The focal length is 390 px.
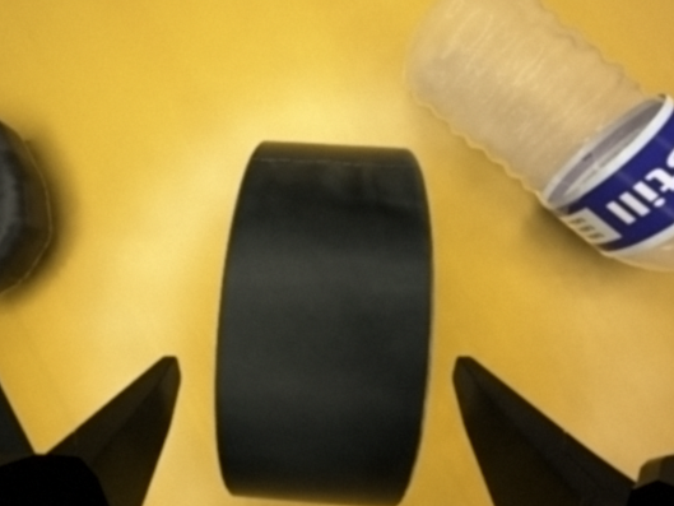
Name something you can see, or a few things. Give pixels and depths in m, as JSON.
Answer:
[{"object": "black tape roll", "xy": [286, 354], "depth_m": 0.086}, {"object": "clear plastic water bottle", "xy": [455, 55], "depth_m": 0.175}]

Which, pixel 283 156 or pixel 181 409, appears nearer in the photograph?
pixel 283 156

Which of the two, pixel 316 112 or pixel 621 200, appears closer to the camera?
pixel 621 200

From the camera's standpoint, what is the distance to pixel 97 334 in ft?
0.673

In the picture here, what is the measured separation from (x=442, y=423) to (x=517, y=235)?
0.361 feet

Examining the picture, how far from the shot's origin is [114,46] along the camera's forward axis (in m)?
0.224

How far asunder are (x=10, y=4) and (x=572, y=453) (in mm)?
342

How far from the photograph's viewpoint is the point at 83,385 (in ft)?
0.661

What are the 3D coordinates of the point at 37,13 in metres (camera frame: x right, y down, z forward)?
(-0.179, -0.143, 0.225)

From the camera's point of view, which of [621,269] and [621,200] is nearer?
[621,200]

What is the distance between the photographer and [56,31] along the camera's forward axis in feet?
0.735

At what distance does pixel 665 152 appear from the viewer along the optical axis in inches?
6.39

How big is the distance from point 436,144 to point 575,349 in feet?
0.439

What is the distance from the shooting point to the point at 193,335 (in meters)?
0.207

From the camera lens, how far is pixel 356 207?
9.8 centimetres

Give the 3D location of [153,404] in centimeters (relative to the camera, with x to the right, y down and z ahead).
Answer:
(-4.9, 4.0, 9.9)

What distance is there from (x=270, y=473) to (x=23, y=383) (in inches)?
7.44

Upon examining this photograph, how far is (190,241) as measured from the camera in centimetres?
21.3
